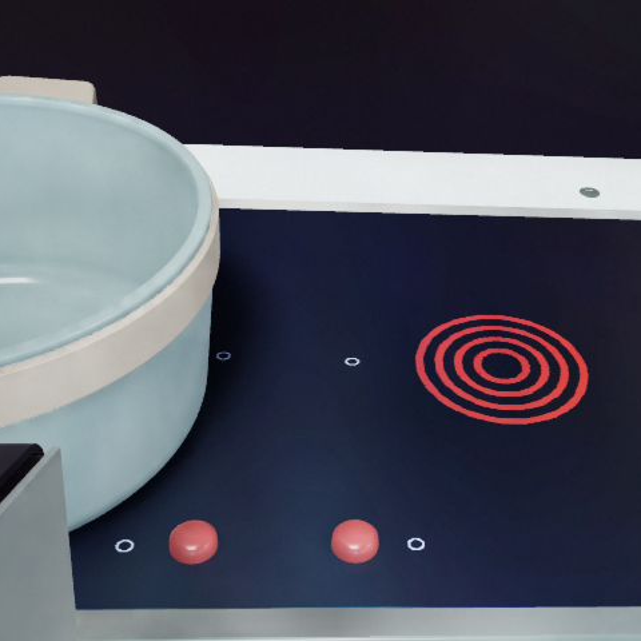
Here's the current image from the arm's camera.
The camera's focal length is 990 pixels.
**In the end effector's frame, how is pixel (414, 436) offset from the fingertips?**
Right 0.6cm; down 3.8cm; forward 13.2cm

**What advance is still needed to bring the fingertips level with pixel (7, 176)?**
17.1cm

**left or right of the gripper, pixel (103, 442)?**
Left

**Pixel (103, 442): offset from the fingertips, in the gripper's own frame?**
Left 6.0cm; down 2.1cm; forward 8.5cm

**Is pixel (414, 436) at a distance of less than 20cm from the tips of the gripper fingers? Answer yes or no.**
Yes

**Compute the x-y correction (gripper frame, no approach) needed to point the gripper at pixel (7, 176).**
Left 10.8cm; up 2.5cm

